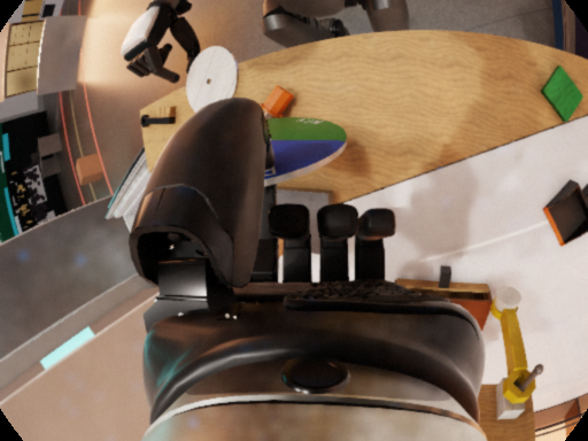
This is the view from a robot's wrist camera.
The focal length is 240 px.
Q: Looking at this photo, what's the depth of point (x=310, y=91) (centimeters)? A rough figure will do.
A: about 26 cm
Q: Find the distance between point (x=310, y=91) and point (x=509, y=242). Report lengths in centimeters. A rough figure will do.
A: about 30 cm
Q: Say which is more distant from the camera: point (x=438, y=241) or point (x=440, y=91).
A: point (x=438, y=241)
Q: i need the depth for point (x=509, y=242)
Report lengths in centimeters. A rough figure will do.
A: about 20 cm
